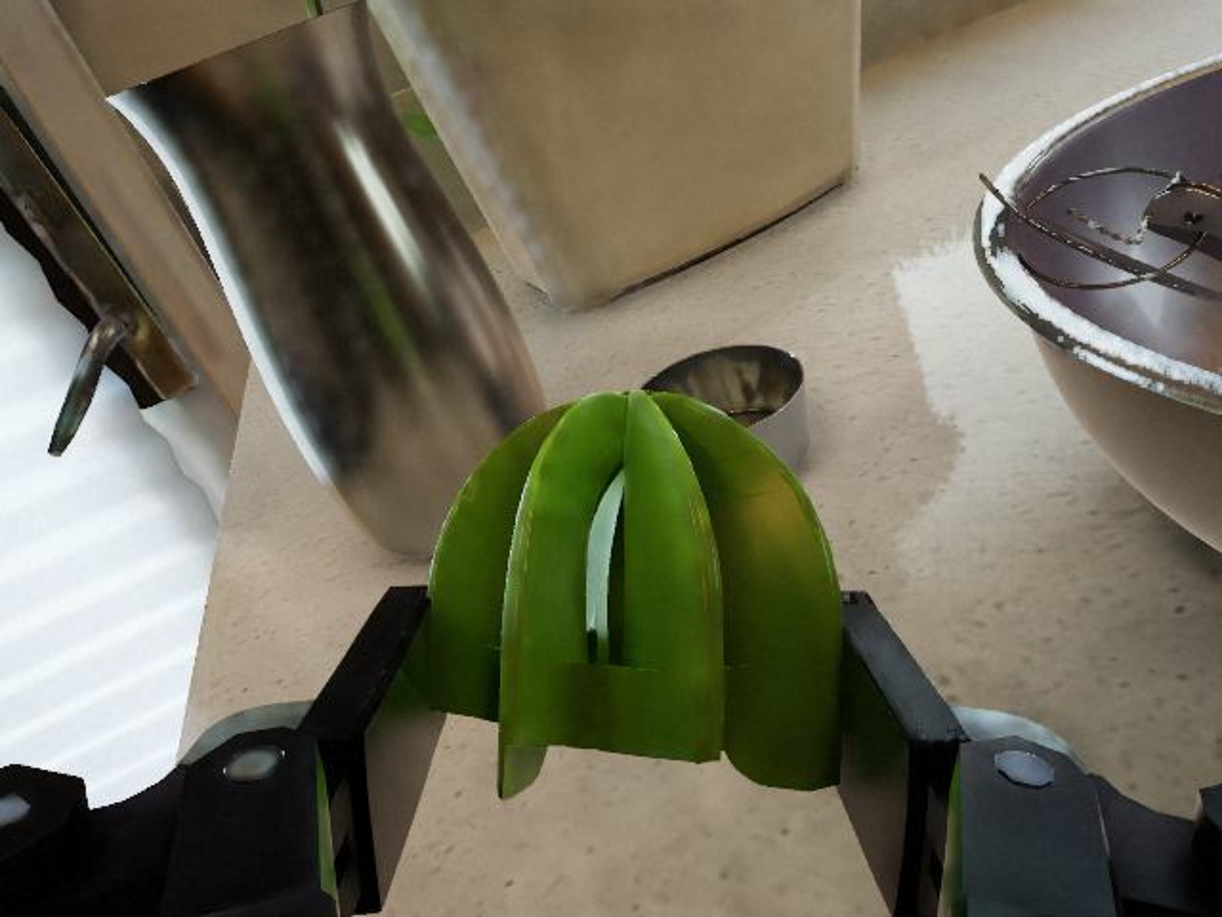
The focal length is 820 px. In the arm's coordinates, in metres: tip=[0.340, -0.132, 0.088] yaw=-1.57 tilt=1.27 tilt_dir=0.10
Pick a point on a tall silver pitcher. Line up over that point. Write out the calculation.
Tall silver pitcher: pixel (380, 272)
Where the gripper would land: (732, 885)
Gap right in the image ≈ -0.061 m
Gap up in the image ≈ 0.134 m
Image right, in the arm's axes = (cos(yaw), sin(yaw)) = (cos(-1.57), sin(-1.57)) = (0.001, -1.000)
Image up, in the arm's axes = (-sin(yaw), cos(yaw)) = (1.000, 0.001)
Move = gap right · image right + gap up · image up = -0.061 · (0.001, -1.000) + 0.134 · (1.000, 0.001) = (0.134, 0.061) m
Goal = tip + move = (0.340, -0.132) + (0.134, 0.061) = (0.474, -0.071) m
Distance to move = √(0.134² + 0.061²) = 0.147 m
Already lined up (within 0.02 m)? 0.147 ≥ 0.02, so no
